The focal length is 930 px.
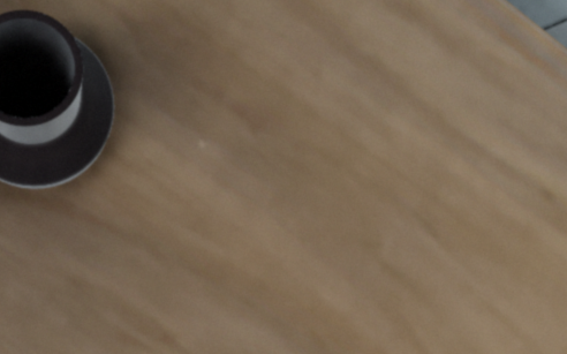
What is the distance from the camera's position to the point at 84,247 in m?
0.475

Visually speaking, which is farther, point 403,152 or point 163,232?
point 403,152

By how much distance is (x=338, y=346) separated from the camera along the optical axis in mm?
504

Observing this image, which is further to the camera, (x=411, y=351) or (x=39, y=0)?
(x=411, y=351)

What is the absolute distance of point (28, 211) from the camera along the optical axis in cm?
47.0

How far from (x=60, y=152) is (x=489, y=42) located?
250 millimetres

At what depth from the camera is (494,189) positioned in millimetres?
530

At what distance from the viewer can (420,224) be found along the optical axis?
519mm

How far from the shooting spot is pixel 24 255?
468 mm

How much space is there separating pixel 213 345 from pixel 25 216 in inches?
4.72

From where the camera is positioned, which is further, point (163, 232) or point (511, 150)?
point (511, 150)

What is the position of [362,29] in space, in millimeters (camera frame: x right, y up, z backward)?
(42, 80, -517)

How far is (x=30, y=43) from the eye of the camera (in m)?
0.391

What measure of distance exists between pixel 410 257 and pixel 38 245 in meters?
0.201

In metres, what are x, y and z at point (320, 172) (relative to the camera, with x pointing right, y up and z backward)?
(0.020, 0.002, -0.507)

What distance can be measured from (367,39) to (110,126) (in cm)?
15.4

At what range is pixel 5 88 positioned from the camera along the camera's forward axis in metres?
0.464

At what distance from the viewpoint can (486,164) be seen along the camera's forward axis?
53.0 centimetres

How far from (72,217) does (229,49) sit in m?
0.123

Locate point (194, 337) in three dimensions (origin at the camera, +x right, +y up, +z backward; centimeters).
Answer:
(-4.7, -8.5, -48.6)

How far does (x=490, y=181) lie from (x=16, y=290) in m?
0.264
